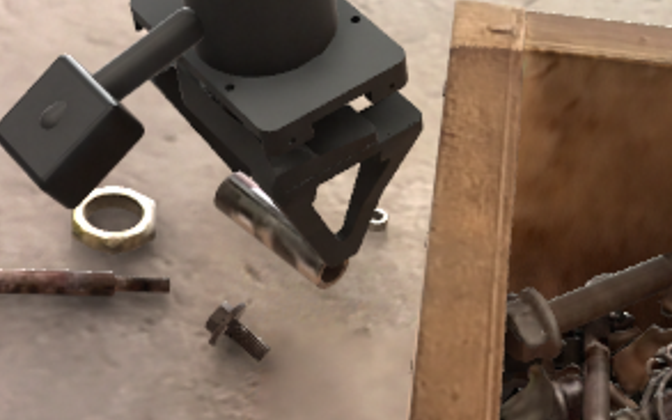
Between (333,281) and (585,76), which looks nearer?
(585,76)

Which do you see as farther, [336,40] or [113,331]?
[113,331]

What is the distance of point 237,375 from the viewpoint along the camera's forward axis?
0.929 m

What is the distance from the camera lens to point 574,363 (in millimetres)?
828

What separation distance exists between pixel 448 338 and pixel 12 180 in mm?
387

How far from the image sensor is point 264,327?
95.2cm

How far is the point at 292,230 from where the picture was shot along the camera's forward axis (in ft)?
3.094

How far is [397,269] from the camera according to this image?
983mm

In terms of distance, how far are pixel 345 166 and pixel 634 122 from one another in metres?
0.126

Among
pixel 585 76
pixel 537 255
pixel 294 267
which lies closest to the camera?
pixel 585 76

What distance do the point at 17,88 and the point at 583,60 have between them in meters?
0.363

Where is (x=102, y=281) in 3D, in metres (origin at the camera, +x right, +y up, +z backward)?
(-0.096, -0.029, -0.950)

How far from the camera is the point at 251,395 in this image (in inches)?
36.24

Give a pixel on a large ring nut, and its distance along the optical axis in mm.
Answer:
(147, 219), 983 mm

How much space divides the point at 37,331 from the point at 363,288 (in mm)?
137

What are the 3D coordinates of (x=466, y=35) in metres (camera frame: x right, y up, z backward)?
(0.043, 0.058, -0.776)

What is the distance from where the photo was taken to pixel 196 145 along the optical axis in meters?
1.039

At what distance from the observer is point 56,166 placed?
836 millimetres

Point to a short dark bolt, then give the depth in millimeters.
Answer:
(248,340), 930 millimeters
